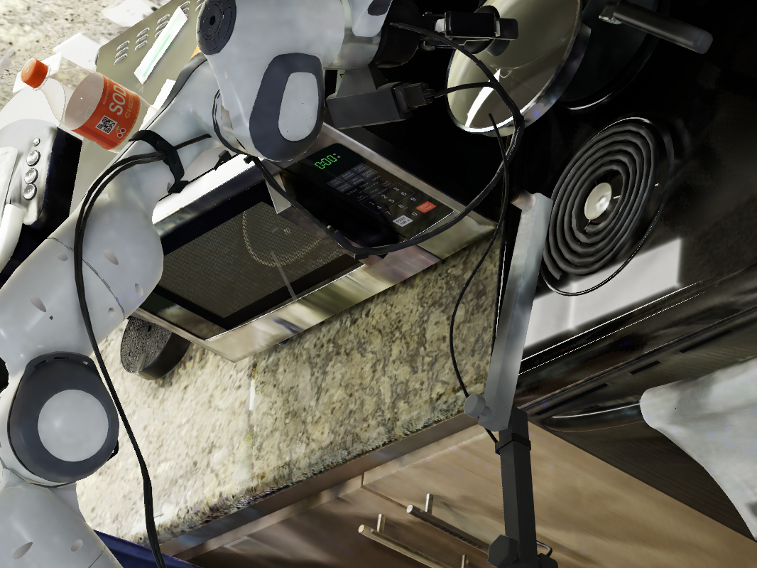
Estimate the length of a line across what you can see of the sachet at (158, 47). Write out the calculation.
Actual span ≈ 9.7 cm
Opposite edges: (138, 78), (183, 12)
Span in the image = sqrt((183 - 138)^2 + (78 - 12)^2) = 80 px
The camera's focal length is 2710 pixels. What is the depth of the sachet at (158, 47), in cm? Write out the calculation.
Depth = focal length * actual span / span in the image = 2710 * 9.7 / 80 = 328.6 cm
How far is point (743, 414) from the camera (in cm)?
270.8
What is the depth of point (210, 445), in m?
3.36
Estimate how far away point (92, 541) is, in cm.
260.7
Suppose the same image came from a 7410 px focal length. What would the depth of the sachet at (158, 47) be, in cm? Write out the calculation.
Depth = focal length * actual span / span in the image = 7410 * 9.7 / 80 = 898.5 cm
